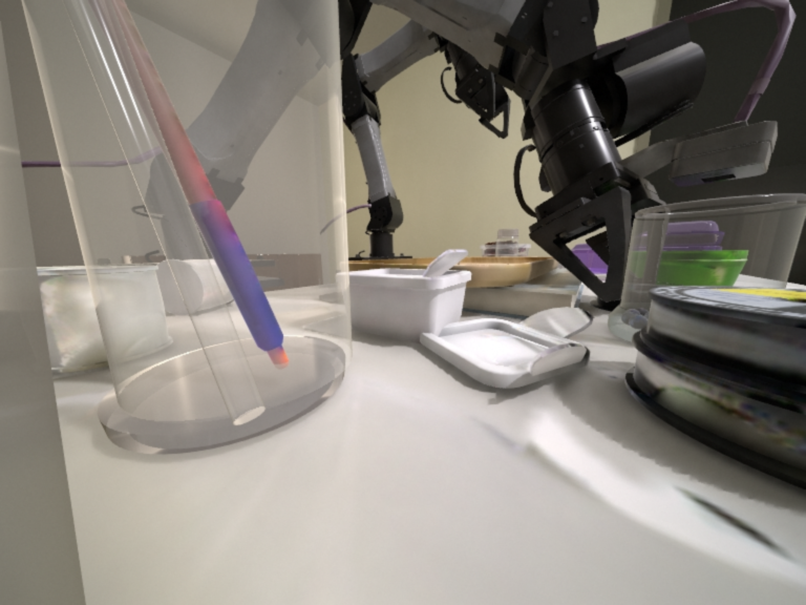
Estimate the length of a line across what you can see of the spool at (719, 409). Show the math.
True size ≈ 1.9 cm
Opposite edges: (704, 445), (732, 381)
Size in the image = √((732 − 704)² + (445 − 381)²) = 70 px
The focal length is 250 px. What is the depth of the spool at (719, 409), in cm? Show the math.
Distance = focal length × true size / size in the image = 250 × 1.9 / 70 = 6.8 cm
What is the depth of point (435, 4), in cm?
24.3
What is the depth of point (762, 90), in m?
0.18
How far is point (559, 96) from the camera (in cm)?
23.5
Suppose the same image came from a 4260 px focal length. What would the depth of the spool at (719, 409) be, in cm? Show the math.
Distance = focal length × true size / size in the image = 4260 × 1.9 / 70 = 115.6 cm
